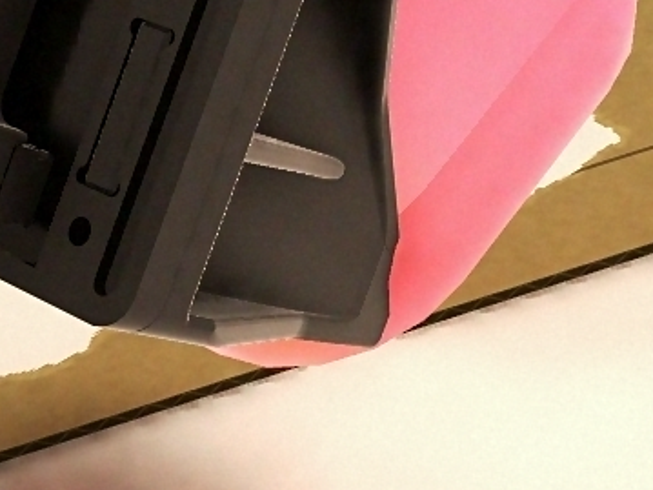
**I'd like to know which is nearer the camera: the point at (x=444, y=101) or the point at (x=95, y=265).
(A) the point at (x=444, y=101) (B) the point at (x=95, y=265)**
(B)

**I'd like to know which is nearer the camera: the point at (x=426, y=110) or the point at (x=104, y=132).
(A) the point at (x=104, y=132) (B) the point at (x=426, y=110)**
(A)

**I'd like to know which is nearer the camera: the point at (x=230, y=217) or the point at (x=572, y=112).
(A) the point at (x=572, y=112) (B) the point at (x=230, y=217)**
(B)

